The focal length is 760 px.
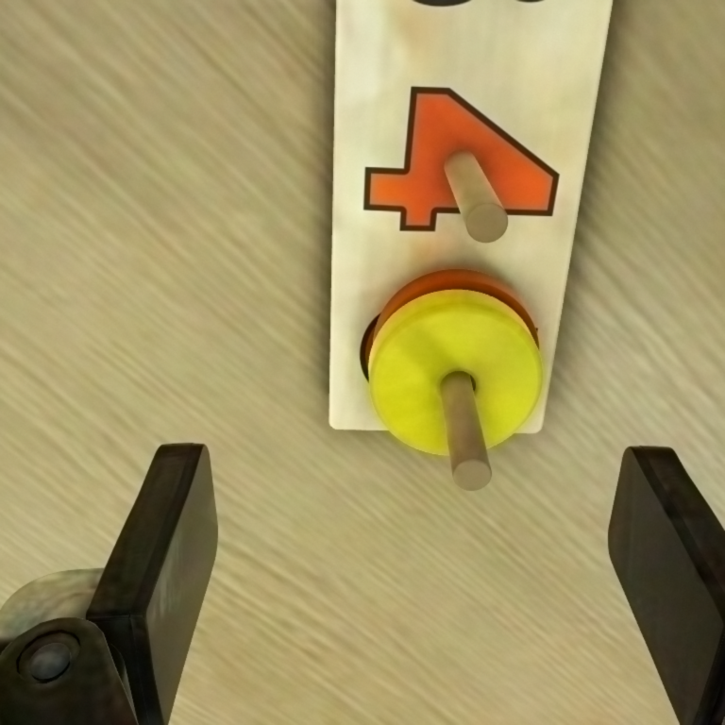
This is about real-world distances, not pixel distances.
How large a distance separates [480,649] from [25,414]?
15.5 cm

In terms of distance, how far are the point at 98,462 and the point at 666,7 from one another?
177 mm

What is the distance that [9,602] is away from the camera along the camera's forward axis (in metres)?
0.093

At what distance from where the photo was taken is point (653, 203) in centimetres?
17.9

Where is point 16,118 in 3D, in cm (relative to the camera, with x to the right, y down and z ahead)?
(-7.6, -5.4, 16.8)

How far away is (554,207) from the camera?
165mm

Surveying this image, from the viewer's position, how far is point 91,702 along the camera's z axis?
0.074 metres

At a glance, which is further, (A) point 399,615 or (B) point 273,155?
(A) point 399,615

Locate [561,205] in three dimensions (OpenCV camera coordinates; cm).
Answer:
(4.3, -3.4, 16.5)

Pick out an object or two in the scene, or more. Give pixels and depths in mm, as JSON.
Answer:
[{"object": "yellow ring", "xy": [470, 324], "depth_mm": 154}]

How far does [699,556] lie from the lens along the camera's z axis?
0.314 ft

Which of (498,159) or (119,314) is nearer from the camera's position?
(498,159)

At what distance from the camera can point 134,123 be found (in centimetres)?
16.9

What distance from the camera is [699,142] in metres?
0.172

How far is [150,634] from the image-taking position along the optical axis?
9.0 cm

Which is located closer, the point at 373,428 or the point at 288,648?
the point at 373,428

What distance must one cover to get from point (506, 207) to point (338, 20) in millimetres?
51

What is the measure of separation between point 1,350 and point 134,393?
0.113 feet
